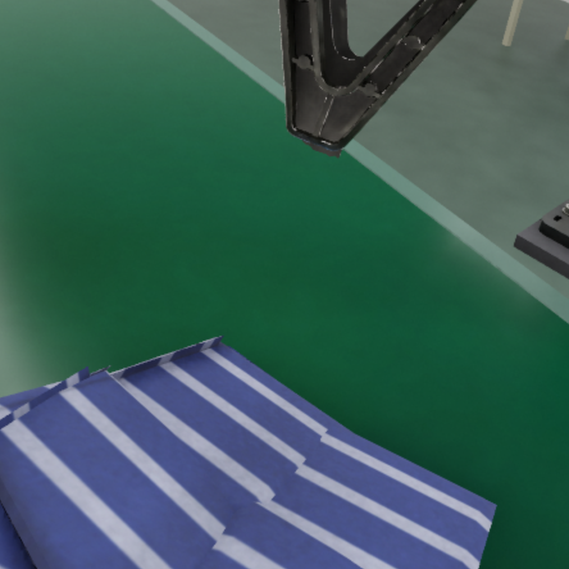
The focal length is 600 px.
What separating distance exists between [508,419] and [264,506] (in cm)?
16.5

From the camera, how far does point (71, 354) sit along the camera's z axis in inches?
13.83

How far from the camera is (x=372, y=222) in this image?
1.517ft

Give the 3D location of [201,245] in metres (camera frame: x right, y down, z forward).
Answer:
(-0.051, -0.028, 0.428)

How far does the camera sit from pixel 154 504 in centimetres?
20.1

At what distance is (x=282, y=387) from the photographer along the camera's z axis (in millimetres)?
290

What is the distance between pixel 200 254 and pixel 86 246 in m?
0.069

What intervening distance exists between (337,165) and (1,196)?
9.73 inches

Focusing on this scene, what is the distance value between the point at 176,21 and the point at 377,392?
622 millimetres

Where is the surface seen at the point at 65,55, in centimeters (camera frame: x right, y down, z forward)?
(-21.4, -23.6, 65.8)

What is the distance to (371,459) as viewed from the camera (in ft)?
0.848

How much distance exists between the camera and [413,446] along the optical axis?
30.9 cm

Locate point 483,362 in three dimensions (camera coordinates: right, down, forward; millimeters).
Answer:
(122, 48, 354)

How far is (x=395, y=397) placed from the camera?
13.08 inches

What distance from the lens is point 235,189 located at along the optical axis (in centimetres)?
48.6

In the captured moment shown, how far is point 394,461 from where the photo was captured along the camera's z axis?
260 millimetres

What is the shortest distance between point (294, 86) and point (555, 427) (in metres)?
0.268

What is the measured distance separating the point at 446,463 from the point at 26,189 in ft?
1.129
